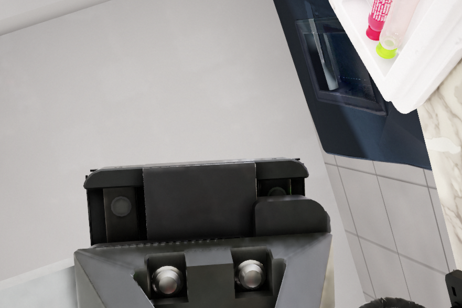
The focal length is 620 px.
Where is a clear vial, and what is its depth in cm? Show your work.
Position in the image: (393, 40)
Edge pixels: (389, 10), (411, 20)
Size in pixels = sqrt((411 - 389)**2 + (20 - 10)**2) = 24 px
Physical size ~ 1.8 cm
Depth = focal length * physical size / size in pixels = 620 * 1.8 / 24 = 46.5 cm
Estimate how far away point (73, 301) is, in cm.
18.5
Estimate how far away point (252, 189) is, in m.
0.17
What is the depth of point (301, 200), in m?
0.17
